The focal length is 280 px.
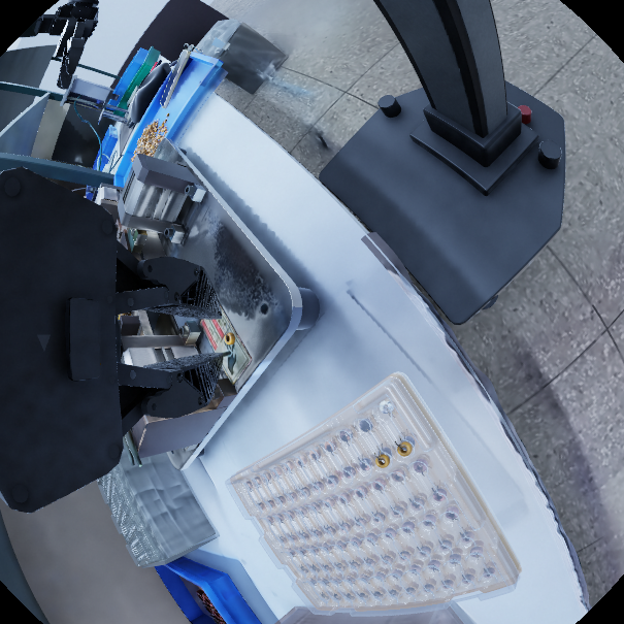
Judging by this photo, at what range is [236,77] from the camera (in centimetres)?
128.6

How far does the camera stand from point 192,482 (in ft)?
1.133

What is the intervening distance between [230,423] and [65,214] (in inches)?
11.06

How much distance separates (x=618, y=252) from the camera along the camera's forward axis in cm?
45.9

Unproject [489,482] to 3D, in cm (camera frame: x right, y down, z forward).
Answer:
(11.9, 11.3, 13.5)

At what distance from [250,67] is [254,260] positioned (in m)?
1.882

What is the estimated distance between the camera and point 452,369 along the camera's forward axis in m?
0.160

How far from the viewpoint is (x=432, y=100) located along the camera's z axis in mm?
423

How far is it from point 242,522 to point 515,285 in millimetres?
878

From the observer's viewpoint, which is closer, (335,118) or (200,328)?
(200,328)

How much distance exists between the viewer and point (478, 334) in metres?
0.746

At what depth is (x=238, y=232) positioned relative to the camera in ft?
0.701

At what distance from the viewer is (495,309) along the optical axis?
0.716 metres

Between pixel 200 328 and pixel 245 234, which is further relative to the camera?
pixel 200 328

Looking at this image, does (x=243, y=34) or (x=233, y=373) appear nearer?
(x=233, y=373)

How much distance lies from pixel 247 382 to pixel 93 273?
0.514 ft

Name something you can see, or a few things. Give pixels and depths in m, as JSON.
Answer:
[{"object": "blue crate", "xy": [201, 577], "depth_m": 0.296}, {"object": "pocket tray", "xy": [412, 529], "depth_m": 0.143}]

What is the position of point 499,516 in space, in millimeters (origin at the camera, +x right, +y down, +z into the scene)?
(132, 141, 125)
